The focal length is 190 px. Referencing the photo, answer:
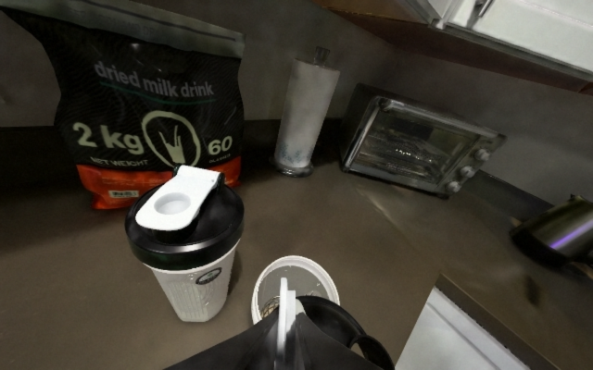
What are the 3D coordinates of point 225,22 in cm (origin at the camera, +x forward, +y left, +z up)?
(41.9, 16.0, 36.7)

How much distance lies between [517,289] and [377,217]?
1.169 ft

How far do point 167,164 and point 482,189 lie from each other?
1150 millimetres

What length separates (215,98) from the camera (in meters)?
0.355

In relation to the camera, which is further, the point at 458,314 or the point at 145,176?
the point at 458,314

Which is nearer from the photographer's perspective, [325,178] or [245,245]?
[245,245]

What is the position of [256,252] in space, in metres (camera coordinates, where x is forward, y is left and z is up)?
(0.362, 0.078, -0.133)

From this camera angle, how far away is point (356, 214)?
529mm

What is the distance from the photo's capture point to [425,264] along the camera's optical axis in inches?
17.61

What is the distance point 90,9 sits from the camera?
0.234 m

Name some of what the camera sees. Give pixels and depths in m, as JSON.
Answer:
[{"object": "lid", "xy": [199, 224], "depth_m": 0.147}, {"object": "bigger cup", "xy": [195, 288], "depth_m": 0.185}, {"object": "kettle jug", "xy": [568, 228], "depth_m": 0.525}, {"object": "electric kettle", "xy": [561, 258], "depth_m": 0.546}, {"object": "paper towel holder", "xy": [308, 170], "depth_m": 0.622}, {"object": "toaster oven", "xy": [383, 126], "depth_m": 0.582}]

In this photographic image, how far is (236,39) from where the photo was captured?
0.338 m

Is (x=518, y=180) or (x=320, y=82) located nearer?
(x=320, y=82)

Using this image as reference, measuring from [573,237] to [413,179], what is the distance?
1.360ft

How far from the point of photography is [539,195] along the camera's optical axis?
70.9cm

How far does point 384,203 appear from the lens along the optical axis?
604 millimetres

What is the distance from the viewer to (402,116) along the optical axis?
1.827 ft

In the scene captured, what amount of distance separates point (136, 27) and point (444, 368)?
98.1 cm
